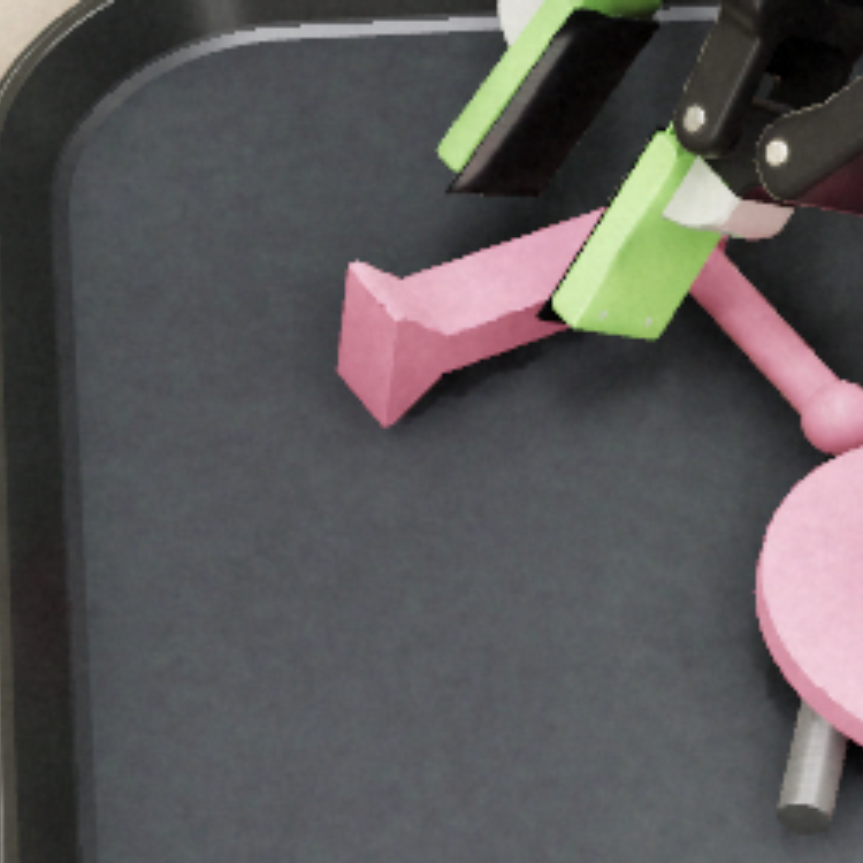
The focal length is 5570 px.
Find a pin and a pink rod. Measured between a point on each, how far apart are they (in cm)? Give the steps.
Pin: at (816, 733), depth: about 92.7 cm
Pink rod: at (509, 291), depth: about 98.1 cm
Difference across the image: about 9.3 cm
Depth difference = 98.1 - 92.7 = 5.4 cm
Distance = sqrt(difference across the image^2 + depth difference^2) = sqrt(9.3^2 + 5.4^2) = 10.8 cm
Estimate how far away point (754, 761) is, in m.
0.93
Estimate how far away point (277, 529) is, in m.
0.96
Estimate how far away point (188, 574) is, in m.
0.95
